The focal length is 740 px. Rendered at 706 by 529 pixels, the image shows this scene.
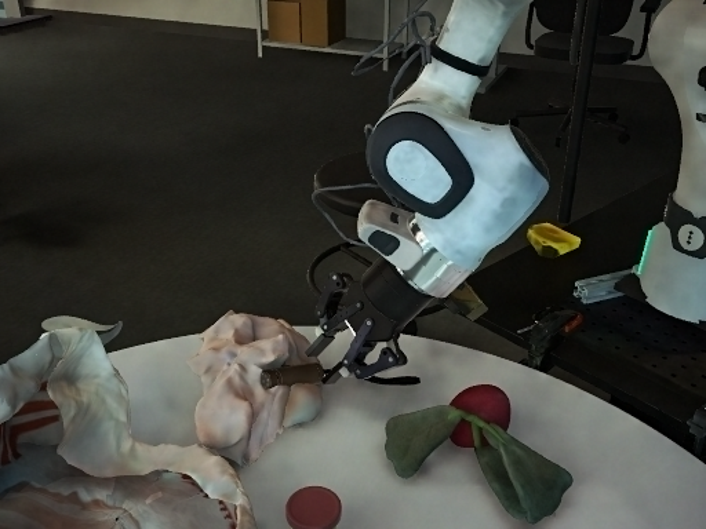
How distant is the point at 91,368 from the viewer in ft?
2.397

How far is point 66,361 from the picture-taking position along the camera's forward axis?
71.4 centimetres

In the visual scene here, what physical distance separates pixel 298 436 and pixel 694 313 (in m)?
0.529

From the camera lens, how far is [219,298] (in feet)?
8.204

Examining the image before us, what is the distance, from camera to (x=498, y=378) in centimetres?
91.0

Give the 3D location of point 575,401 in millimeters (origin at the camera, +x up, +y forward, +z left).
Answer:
(-162, 871, -264)

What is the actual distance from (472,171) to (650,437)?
371 mm

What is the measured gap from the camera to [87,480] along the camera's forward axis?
0.747 meters

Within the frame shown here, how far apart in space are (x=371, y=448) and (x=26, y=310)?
6.431ft

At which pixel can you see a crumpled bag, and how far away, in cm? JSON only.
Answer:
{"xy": [221, 426], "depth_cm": 76.2}

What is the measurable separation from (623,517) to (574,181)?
662mm

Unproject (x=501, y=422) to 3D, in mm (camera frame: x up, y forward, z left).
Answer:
(-165, 770, -155)

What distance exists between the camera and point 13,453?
78.6 centimetres

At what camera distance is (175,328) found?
2338mm

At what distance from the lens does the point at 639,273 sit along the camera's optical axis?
3.407 feet

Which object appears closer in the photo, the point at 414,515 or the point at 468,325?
the point at 414,515

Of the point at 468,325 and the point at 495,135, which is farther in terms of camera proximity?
the point at 468,325

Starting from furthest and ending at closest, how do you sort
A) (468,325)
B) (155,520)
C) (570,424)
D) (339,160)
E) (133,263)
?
(133,263) > (468,325) > (339,160) > (570,424) > (155,520)
